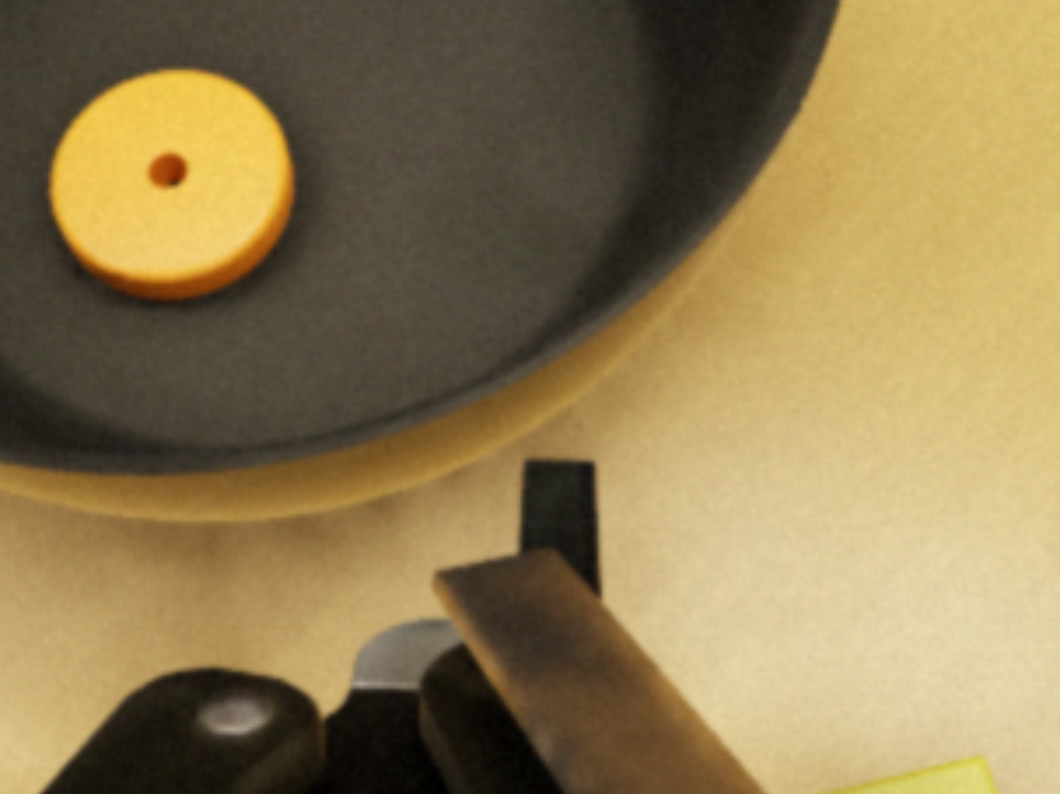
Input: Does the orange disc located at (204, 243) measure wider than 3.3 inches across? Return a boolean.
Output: false
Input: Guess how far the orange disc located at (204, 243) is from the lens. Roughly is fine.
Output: From where the picture was taken, the orange disc located at (204, 243) is about 11 inches away.
